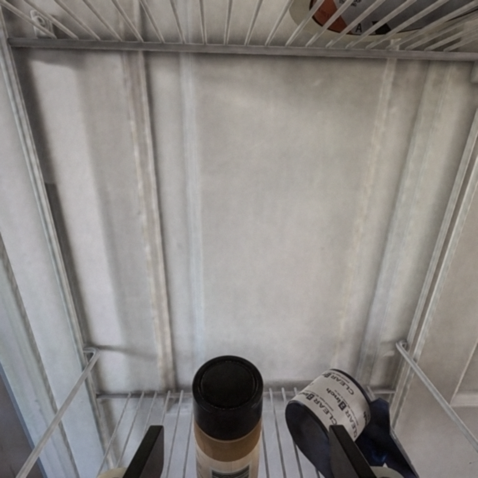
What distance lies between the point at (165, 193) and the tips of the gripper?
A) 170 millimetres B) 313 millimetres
A
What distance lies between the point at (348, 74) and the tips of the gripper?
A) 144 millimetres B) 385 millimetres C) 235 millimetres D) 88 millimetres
C
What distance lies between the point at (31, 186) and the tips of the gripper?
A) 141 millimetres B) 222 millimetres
B
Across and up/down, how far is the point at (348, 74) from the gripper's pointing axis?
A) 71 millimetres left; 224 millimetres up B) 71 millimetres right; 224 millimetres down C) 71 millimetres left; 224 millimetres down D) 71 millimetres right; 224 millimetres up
D
